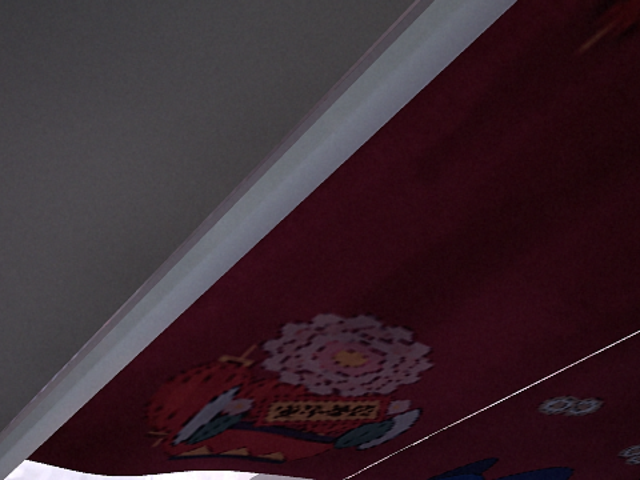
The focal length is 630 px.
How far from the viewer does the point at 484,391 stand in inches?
25.12

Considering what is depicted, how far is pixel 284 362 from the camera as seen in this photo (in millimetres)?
539

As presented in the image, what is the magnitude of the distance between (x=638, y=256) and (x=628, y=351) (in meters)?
0.150

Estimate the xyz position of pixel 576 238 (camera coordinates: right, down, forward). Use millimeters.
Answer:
(187, -1, 462)

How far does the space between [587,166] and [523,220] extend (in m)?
0.056

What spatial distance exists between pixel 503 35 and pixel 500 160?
0.091 m

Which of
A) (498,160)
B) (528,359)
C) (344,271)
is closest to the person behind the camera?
(498,160)

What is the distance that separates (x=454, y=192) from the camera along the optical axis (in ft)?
1.354

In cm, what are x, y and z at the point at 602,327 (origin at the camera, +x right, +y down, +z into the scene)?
(25.1, 7.8, 56.5)

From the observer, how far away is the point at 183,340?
0.482 metres

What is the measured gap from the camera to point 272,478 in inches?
58.75

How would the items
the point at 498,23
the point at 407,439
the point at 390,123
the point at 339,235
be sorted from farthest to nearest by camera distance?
the point at 407,439 → the point at 339,235 → the point at 390,123 → the point at 498,23

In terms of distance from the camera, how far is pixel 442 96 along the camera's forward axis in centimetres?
35.1

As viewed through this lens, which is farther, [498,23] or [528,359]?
[528,359]

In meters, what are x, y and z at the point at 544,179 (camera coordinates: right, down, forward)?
(0.146, -0.039, 0.411)

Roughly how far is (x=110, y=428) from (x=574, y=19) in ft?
1.536

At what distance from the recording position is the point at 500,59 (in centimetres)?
33.8

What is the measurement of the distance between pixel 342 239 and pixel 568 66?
0.174 m

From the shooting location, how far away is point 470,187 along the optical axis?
411 mm

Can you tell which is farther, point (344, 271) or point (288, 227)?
point (344, 271)

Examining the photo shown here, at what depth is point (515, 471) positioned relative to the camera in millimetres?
815

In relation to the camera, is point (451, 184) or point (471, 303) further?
point (471, 303)

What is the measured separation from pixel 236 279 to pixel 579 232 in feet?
0.813
